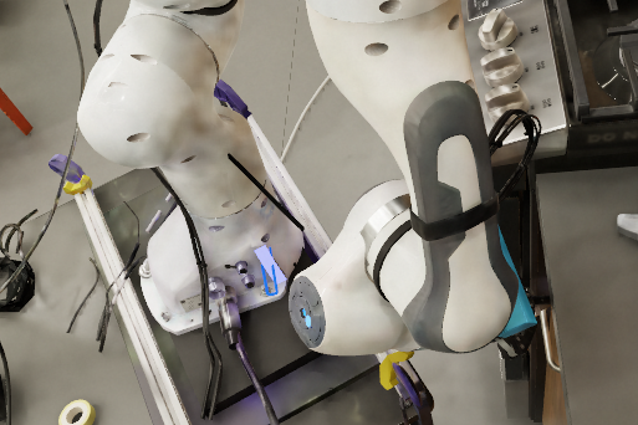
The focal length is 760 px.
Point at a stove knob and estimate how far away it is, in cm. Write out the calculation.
Position in the image: (504, 60)
Opposite edges: (482, 72), (520, 62)
Size in pixels = sqrt((520 - 482)^2 + (72 - 62)^2) = 39 px
Real size: about 4.9 cm
Distance from the camera = focal length * real size / size in pixels = 760 * 4.9 / 39 = 95.5 cm
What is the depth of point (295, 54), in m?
2.579
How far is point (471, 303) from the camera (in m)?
0.607
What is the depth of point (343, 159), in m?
2.234
